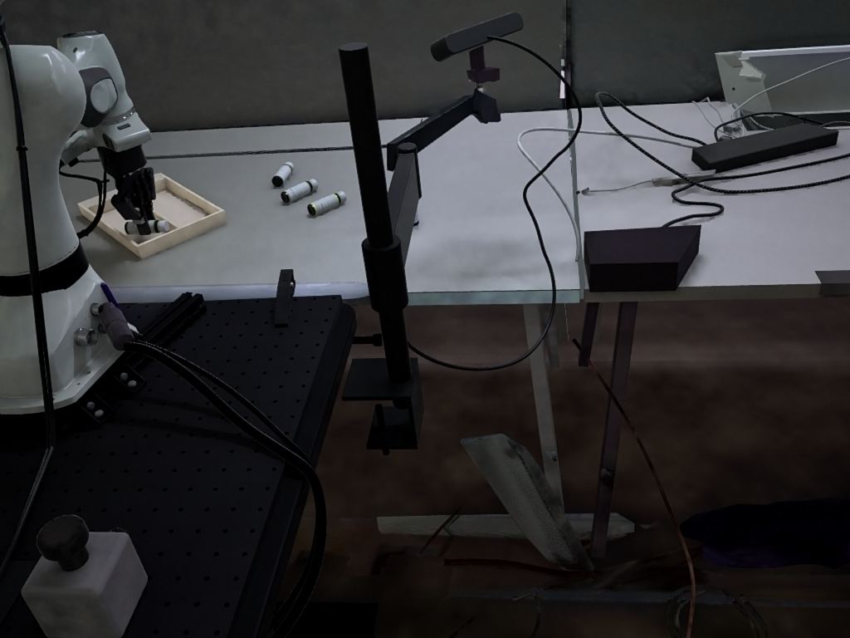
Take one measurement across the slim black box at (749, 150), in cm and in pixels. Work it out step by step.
Real span ≈ 28.4 cm
Edge pixels: (694, 163), (834, 130)
Apparent span = √((834 − 694)² + (163 − 130)²) = 144 px
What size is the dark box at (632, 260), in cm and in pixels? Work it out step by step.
Real span ≈ 17.7 cm
Edge pixels: (584, 263), (695, 257)
Apparent span = √((695 − 584)² + (263 − 257)²) = 111 px
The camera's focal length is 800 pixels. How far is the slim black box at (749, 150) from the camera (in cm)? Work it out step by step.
Depth = focal length × real span ÷ apparent span = 800 × 28.4 ÷ 144 = 157.8 cm
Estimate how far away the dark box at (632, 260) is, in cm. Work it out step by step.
Depth = focal length × real span ÷ apparent span = 800 × 17.7 ÷ 111 = 127.6 cm
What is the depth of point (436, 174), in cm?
162.4
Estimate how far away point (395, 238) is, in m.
0.915
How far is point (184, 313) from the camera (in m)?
1.157
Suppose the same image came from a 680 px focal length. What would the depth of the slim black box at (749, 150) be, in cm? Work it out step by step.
Depth = focal length × real span ÷ apparent span = 680 × 28.4 ÷ 144 = 134.1 cm
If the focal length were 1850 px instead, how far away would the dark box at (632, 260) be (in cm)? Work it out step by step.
Depth = focal length × real span ÷ apparent span = 1850 × 17.7 ÷ 111 = 295.0 cm
